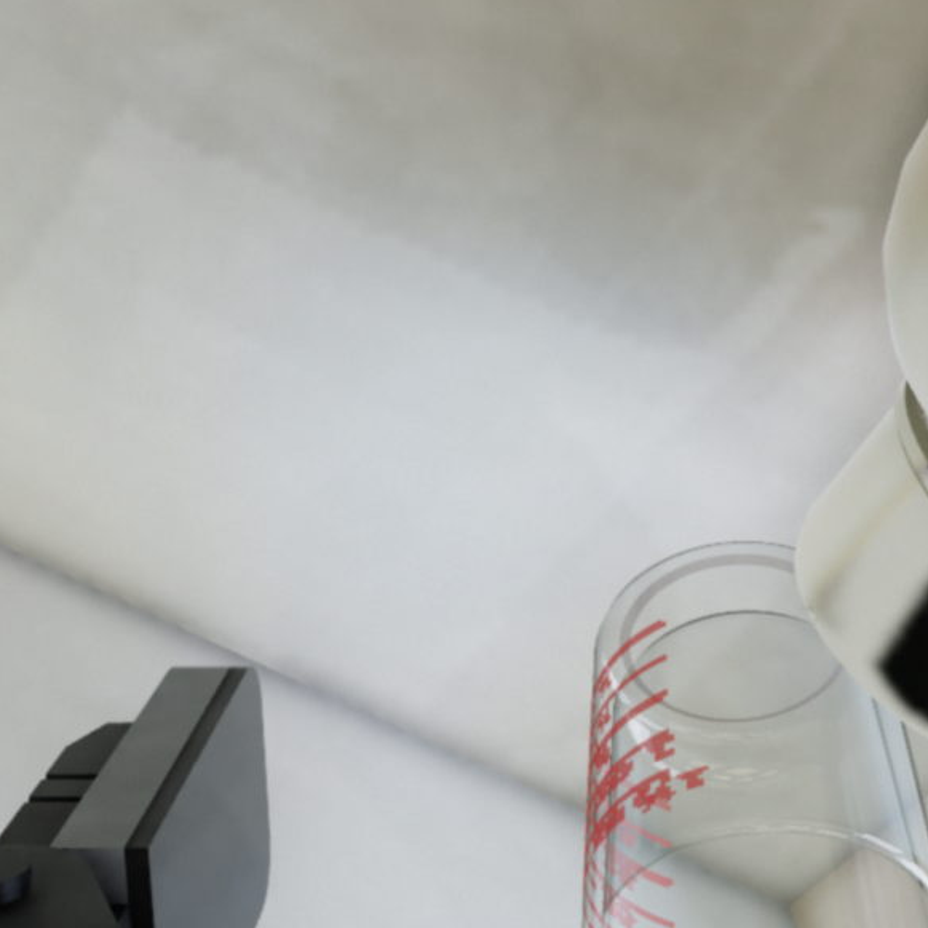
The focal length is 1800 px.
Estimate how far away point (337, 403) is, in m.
0.23
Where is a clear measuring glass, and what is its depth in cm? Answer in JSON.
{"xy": [777, 834], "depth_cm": 25.0}
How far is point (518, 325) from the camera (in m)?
0.22
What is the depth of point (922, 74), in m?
0.20
